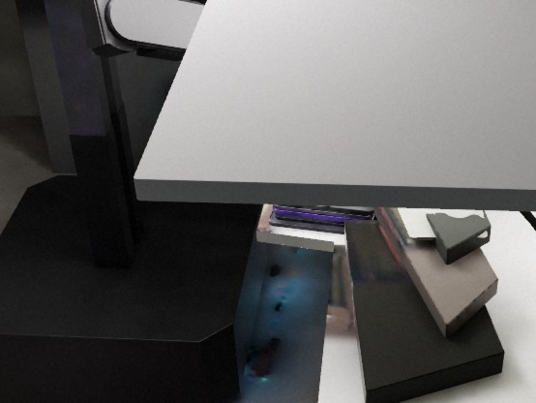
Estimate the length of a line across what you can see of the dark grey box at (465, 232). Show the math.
Physical size ≈ 8.4 cm
Edges: (430, 240), (491, 228)
Size in pixels = √((491 - 430)² + (240 - 228)²) = 62 px
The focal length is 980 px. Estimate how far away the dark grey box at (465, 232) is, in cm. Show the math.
Distance from the camera = focal length · physical size / size in pixels = 980 · 8.4 / 62 = 132.8 cm
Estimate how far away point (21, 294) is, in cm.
216.4
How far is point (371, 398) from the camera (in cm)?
117.5
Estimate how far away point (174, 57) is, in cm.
161.6
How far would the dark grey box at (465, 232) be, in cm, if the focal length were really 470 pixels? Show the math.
Distance from the camera = focal length · physical size / size in pixels = 470 · 8.4 / 62 = 63.7 cm
